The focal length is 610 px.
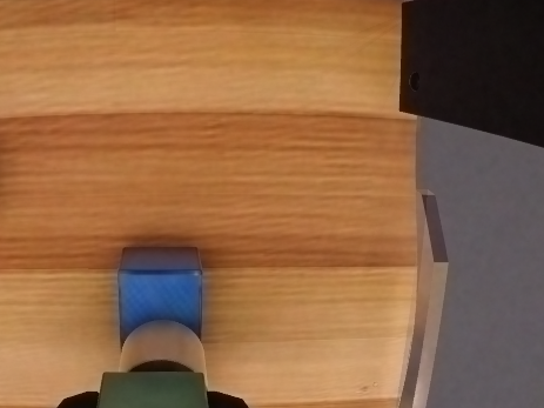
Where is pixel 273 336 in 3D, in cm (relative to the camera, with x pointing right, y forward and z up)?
(0.1, 24.1, -5.3)

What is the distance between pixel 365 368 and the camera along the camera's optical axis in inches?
9.90

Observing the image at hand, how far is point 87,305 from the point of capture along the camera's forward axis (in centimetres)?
22.5

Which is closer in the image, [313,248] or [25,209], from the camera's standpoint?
[25,209]

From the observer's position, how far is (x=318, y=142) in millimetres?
227

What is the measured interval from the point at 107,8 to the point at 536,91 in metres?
0.142

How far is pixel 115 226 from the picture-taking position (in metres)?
0.220

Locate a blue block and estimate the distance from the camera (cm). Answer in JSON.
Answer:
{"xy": [150, 289], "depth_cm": 19.8}

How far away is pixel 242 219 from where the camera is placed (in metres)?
0.228

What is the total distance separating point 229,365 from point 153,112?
4.12 inches

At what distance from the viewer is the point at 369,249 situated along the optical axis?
0.785 ft

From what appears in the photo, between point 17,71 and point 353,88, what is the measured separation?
0.122 m

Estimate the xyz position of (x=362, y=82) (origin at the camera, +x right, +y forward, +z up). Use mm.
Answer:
(34, 224, 45)

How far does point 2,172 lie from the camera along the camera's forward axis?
0.208 m

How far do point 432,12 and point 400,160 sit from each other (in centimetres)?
6.1

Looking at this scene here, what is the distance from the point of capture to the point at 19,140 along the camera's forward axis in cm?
20.7
